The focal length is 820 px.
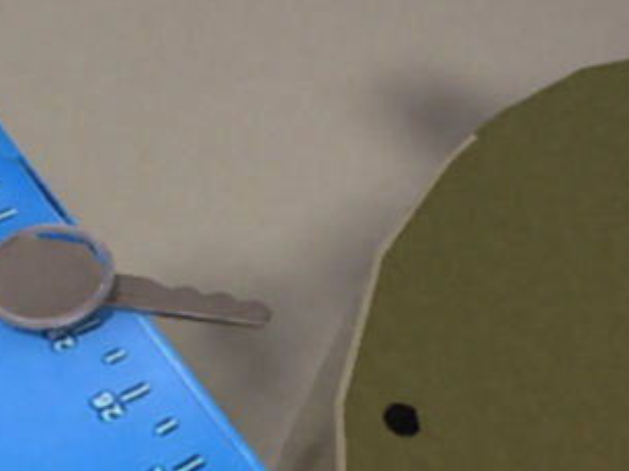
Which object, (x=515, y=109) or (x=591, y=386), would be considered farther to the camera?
(x=515, y=109)

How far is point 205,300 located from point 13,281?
4.2 centimetres

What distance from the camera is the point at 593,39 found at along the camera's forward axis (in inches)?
46.62

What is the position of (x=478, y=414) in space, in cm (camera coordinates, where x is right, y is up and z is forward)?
(5.4, -6.0, 27.9)

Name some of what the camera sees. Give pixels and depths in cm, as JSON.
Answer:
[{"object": "key", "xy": [39, 271], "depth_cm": 17.2}]

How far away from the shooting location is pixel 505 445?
273 mm

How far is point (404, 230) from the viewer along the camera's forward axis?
1.079 feet

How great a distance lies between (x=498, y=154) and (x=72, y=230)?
24.1cm

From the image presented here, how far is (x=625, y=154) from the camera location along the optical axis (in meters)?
0.398

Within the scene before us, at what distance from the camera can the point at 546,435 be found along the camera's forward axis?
28.0 centimetres

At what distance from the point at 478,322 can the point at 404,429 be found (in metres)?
0.059

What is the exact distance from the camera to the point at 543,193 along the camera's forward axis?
0.365m

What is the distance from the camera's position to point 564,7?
4.028 ft

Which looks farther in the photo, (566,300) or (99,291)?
(566,300)

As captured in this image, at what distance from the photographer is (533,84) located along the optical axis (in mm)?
1076

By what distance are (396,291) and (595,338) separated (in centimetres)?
7.6

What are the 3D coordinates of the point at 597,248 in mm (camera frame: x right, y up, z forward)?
(114, -6, 349)
